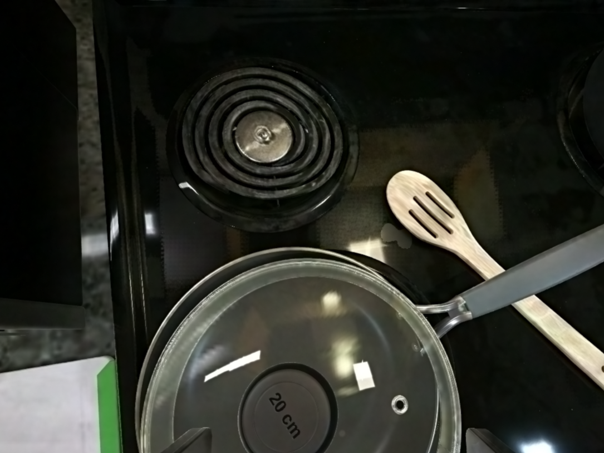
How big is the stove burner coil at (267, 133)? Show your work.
Real size ~ 14.8 cm
Edges: (183, 123), (342, 143)
Size in the image = sqrt((342 - 183)**2 + (143 - 123)**2) = 160 px
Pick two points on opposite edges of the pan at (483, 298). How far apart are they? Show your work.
Real size ~ 2.4 cm
Edges: (528, 259), (542, 290)
Size in the image = sqrt((542 - 528)**2 + (290 - 259)**2) = 34 px
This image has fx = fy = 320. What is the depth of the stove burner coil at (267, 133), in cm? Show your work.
Depth = focal length * real size / size in the image = 320 * 14.8 / 160 = 29.6 cm
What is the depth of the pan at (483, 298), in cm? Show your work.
Depth = focal length * real size / size in the image = 320 * 2.4 / 34 = 22.6 cm
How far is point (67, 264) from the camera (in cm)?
29.0
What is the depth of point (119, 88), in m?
0.30
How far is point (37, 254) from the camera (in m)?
0.26
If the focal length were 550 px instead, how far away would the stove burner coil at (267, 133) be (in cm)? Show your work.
Depth = focal length * real size / size in the image = 550 * 14.8 / 160 = 50.9 cm
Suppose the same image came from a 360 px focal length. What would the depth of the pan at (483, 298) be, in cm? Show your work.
Depth = focal length * real size / size in the image = 360 * 2.4 / 34 = 25.4 cm
